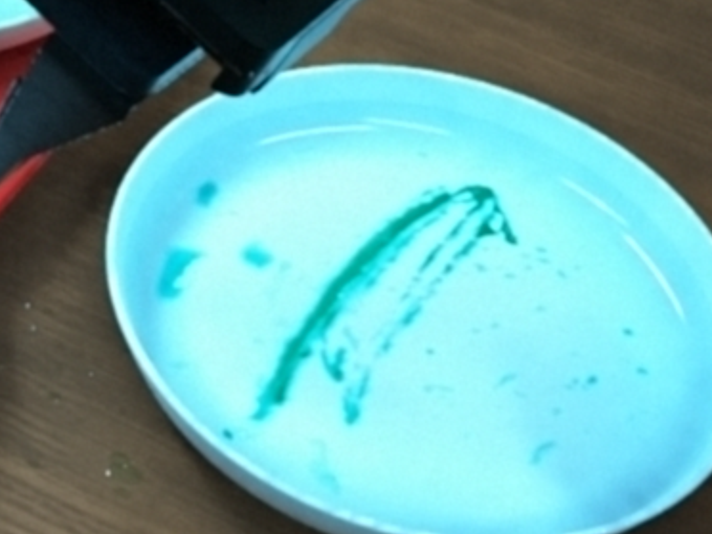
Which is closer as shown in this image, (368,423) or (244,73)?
(244,73)

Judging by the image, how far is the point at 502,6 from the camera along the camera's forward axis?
634 millimetres

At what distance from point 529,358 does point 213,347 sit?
92mm

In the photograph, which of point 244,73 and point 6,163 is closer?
point 244,73

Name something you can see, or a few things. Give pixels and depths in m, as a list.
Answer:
- pale blue dirty plate (498, 267): 0.526 m

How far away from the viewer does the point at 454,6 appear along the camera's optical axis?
0.628 meters

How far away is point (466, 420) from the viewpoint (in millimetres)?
480

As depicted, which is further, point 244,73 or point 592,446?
point 592,446

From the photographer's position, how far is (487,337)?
50.4 centimetres

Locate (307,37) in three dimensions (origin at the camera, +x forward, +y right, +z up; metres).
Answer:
(0.320, -0.009, 0.042)

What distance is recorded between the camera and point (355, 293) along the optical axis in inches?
19.91

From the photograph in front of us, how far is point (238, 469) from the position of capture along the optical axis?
432 mm

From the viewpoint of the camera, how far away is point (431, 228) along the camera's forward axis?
53.2 cm

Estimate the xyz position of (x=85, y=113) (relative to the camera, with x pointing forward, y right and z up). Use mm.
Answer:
(322, -50, 29)

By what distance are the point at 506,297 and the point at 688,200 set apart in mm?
93

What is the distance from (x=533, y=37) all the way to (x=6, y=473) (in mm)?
273

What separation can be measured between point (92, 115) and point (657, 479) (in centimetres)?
22.1

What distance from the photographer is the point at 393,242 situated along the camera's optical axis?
1.721 feet
